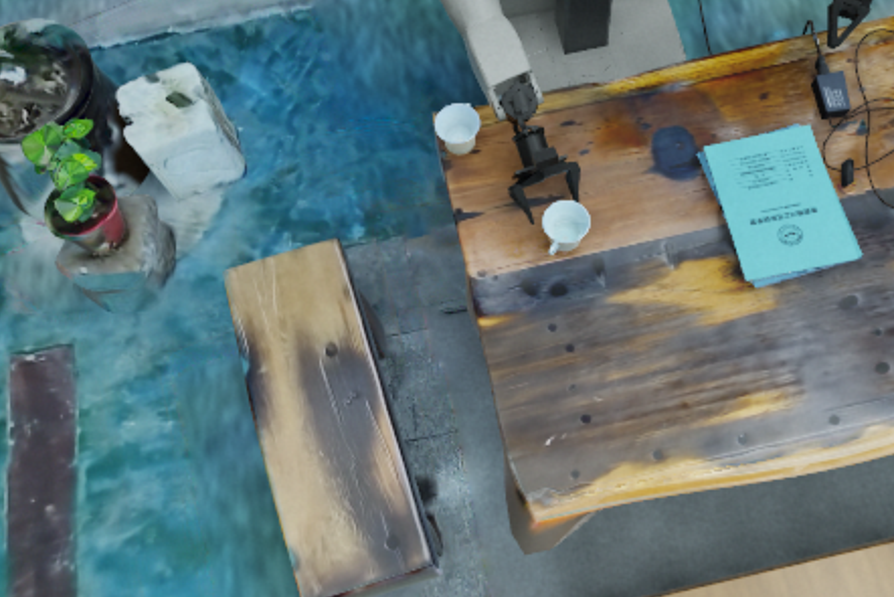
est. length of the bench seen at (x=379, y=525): 0.8 m
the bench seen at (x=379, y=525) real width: 0.3 m
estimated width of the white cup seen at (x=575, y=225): 0.1 m
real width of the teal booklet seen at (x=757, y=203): 0.2 m
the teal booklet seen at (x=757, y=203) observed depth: 1.7 m
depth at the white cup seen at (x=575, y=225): 1.7 m
